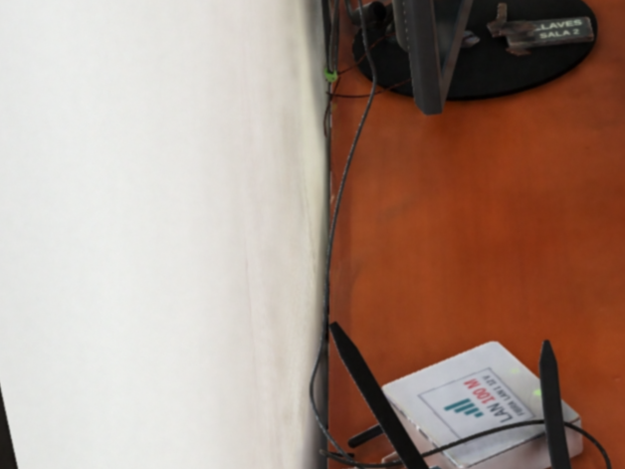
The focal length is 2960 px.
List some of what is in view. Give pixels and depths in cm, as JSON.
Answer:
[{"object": "keys", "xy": [519, 44], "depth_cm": 238.9}]

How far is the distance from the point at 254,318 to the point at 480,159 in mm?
546

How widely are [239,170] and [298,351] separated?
27.8 cm

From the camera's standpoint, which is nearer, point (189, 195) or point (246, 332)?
point (189, 195)

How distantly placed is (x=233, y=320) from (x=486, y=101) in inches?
29.41

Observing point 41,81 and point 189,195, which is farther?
point 189,195

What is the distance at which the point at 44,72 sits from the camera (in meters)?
1.07

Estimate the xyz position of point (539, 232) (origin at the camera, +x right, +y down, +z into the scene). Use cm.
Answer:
(16.7, -0.1, 217.0)

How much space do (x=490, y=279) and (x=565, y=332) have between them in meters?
0.09

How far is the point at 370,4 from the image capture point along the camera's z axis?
7.860 ft

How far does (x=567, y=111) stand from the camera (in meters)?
2.32

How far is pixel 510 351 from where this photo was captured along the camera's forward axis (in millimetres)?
2044

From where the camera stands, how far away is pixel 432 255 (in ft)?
7.09

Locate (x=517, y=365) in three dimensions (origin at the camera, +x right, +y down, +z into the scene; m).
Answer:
(0.137, 0.088, 1.977)

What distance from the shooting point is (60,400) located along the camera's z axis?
103.0cm

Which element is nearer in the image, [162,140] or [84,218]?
[84,218]

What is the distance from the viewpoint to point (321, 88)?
2.35 metres

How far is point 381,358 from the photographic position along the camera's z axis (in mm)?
2054
